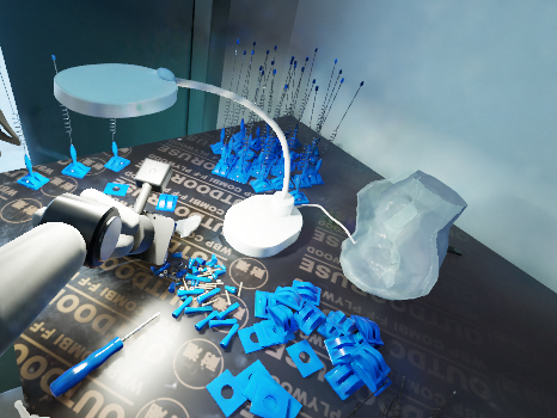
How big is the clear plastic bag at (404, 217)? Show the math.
Physical size ≈ 22.0 cm
Edge pixels: (373, 294), (423, 172)
Size in the image = sqrt((423 - 373)^2 + (294 - 172)^2) = 132 px
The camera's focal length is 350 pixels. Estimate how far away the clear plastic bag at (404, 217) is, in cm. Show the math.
Depth = focal length * physical size / size in the image = 350 * 22.0 / 132 = 58.3 cm
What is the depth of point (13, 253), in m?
0.252
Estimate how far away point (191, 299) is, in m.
0.512
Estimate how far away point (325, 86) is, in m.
0.965
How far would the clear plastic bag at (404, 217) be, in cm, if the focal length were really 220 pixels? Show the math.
Depth = focal length * physical size / size in the image = 220 * 22.0 / 132 = 36.7 cm
